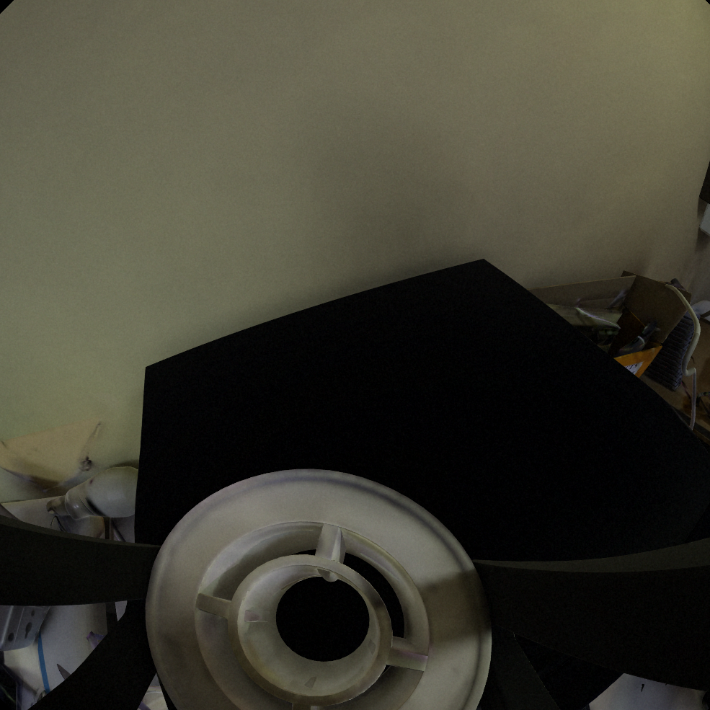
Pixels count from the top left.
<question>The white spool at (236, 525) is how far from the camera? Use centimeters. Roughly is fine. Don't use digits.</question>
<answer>five centimetres</answer>
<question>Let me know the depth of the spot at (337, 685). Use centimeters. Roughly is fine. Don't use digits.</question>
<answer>four centimetres</answer>
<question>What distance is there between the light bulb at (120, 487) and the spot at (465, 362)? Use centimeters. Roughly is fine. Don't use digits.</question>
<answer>twenty-nine centimetres</answer>
